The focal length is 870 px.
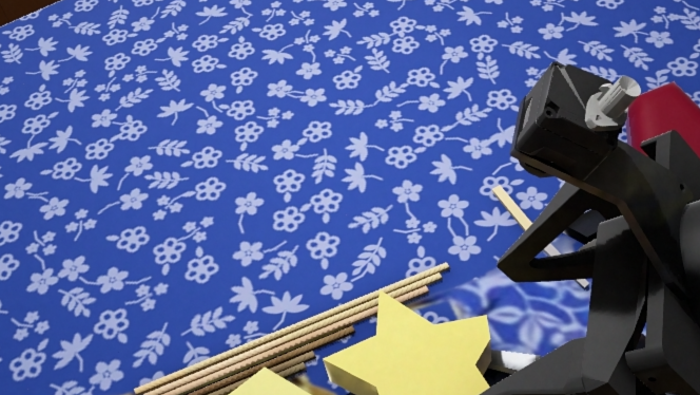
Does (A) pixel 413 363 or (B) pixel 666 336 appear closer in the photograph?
(B) pixel 666 336

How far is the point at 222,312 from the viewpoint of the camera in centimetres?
47.8

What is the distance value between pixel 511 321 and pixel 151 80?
317mm

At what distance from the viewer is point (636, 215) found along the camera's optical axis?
0.891ft

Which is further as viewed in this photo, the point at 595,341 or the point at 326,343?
the point at 326,343

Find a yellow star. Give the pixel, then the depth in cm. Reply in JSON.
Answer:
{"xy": [416, 373], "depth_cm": 40.1}

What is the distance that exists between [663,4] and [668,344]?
1.297 feet

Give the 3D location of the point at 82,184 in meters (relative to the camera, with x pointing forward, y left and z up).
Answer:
(0.559, 0.169, 0.009)

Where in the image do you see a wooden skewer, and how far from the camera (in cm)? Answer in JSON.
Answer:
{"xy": [273, 345], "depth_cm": 45.5}

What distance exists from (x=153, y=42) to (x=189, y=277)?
0.226m

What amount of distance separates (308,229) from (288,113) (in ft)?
0.335

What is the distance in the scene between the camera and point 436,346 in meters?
0.409

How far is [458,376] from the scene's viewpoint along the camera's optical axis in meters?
0.397

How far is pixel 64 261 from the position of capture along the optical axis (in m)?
0.519

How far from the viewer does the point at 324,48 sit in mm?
617

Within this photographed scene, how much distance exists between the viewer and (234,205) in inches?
20.82

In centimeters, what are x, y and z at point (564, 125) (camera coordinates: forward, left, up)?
(25.2, -6.3, 2.1)

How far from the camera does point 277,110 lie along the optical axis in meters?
0.580

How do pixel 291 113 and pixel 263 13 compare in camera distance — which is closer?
pixel 291 113
